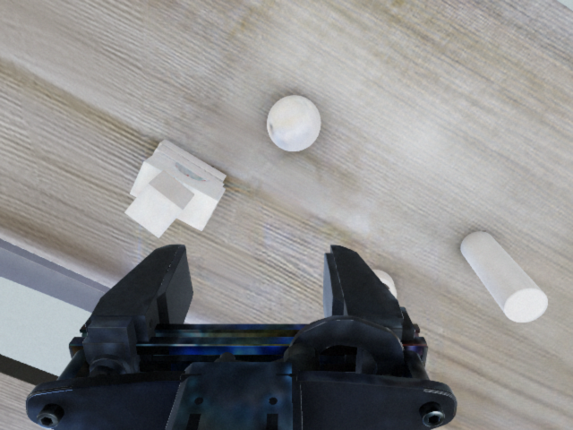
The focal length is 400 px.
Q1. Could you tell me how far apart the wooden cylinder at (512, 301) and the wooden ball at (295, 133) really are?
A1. approx. 19.5 cm

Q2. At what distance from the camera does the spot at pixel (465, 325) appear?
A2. approx. 40.6 cm

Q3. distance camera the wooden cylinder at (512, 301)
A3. approx. 28.5 cm

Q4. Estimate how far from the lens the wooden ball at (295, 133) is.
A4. approx. 29.8 cm

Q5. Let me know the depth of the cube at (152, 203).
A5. approx. 27.2 cm

